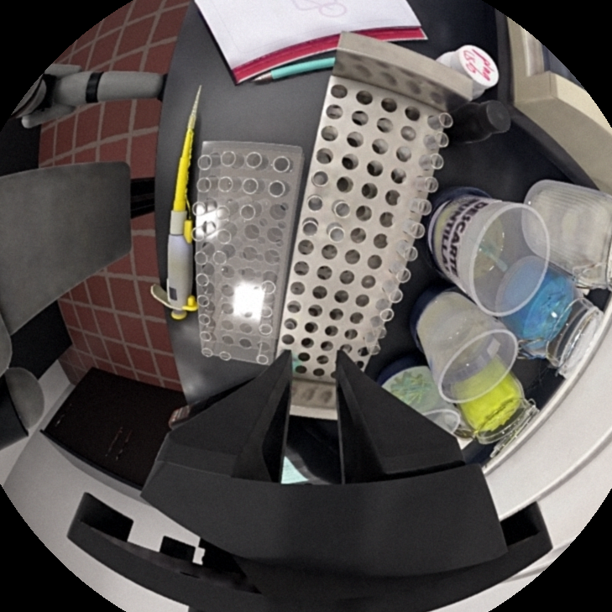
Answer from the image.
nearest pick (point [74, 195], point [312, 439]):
point [74, 195]
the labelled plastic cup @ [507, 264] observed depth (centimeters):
19.2
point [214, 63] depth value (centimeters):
15.1
